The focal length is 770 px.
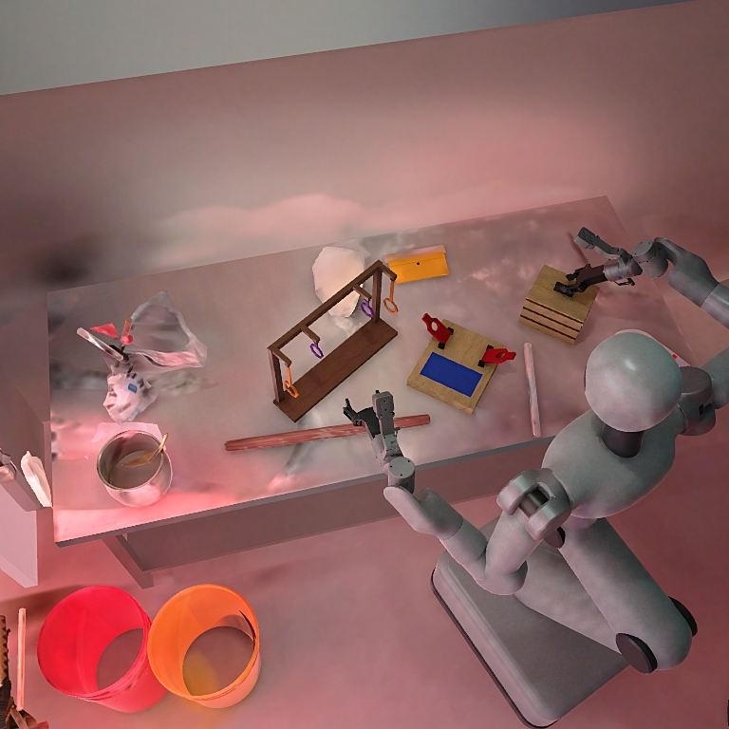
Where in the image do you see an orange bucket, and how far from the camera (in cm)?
(170, 620), 225.6 cm

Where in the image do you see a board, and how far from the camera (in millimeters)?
(460, 363), 2162 millimeters

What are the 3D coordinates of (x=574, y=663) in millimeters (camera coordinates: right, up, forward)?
(607, -865, 2220)

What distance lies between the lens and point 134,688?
2.181 metres

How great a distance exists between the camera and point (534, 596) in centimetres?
220.7

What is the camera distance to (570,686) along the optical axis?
218.7cm

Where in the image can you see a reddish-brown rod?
(349,429)

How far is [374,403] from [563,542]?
62.7cm

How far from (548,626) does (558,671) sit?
0.125 metres

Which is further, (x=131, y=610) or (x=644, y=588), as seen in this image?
(x=131, y=610)

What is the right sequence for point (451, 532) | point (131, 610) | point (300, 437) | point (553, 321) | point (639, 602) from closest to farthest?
point (451, 532)
point (639, 602)
point (300, 437)
point (553, 321)
point (131, 610)

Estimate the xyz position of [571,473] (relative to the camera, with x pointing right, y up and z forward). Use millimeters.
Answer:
(417, -218, 1543)

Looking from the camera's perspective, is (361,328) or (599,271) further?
(361,328)

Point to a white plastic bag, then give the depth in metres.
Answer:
(123, 401), 2.018 metres

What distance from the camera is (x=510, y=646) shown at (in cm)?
224.1

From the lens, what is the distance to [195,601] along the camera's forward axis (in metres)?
2.288

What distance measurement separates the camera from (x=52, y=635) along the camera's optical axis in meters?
2.173

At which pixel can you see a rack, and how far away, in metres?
(356, 350), 2.201 metres

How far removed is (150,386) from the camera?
2086 millimetres

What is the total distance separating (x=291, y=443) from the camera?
2.052 metres

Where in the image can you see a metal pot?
(138, 477)

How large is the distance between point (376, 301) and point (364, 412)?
44.4 centimetres

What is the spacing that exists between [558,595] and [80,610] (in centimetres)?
137.7
